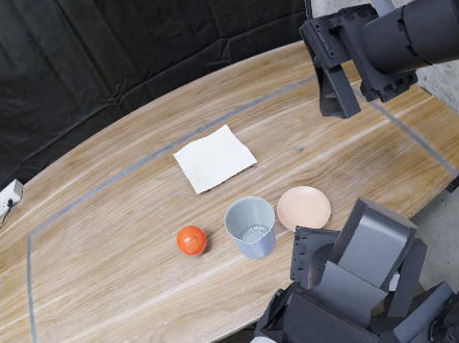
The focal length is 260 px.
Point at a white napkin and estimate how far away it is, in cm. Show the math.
Pixel: (205, 156)
Edge pixels: (185, 174), (240, 142)
Size in the image = √((240 − 185)² + (174 − 142)²) = 64 px
Physical size ≈ 14.8 cm
Depth = focal length × physical size ÷ size in the image = 260 × 14.8 ÷ 64 = 60.1 cm
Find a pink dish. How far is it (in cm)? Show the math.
Pixel: (307, 213)
Edge pixels: (276, 211), (329, 204)
Size in the image = √((329 − 276)² + (211 − 204)²) = 53 px
Physical size ≈ 10.1 cm
Depth = focal length × physical size ÷ size in the image = 260 × 10.1 ÷ 53 = 49.5 cm
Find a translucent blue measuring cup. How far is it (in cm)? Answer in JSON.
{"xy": [259, 215], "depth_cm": 44.8}
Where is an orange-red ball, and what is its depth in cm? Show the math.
Pixel: (186, 238)
Edge pixels: (191, 225), (191, 255)
Size in the image = 255 − 225 = 30 px
Physical size ≈ 5.3 cm
Depth = focal length × physical size ÷ size in the image = 260 × 5.3 ÷ 30 = 45.9 cm
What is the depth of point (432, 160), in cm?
48.2
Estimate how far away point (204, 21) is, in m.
0.681
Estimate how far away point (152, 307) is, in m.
0.435
